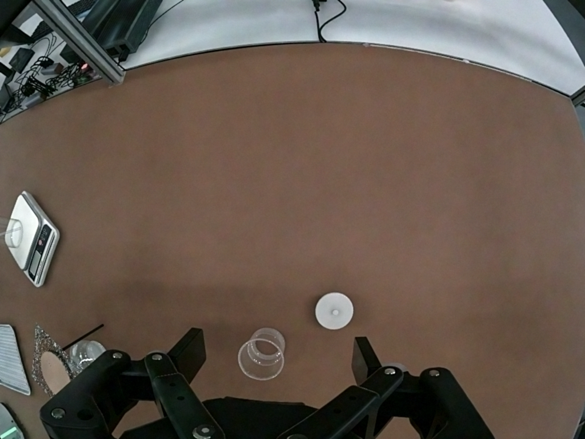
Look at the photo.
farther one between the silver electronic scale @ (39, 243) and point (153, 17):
point (153, 17)
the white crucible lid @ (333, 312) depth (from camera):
336 mm
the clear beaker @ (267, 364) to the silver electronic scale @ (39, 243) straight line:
529 mm
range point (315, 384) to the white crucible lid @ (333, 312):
139 mm
